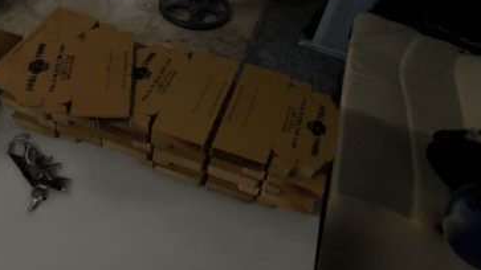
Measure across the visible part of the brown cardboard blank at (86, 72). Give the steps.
Physical span ≈ 22.0 cm
Edges: (14, 69), (130, 75)
Span in the image = √((130 − 14)² + (75 − 69)²) = 116 px
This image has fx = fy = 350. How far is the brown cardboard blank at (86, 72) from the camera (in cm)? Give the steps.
Depth = focal length × physical span ÷ span in the image = 350 × 22.0 ÷ 116 = 66.4 cm
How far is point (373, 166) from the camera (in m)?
1.26
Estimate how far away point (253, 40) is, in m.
2.34
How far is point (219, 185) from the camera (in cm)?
73.6
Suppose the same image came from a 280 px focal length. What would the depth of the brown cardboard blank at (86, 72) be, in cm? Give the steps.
Depth = focal length × physical span ÷ span in the image = 280 × 22.0 ÷ 116 = 53.1 cm
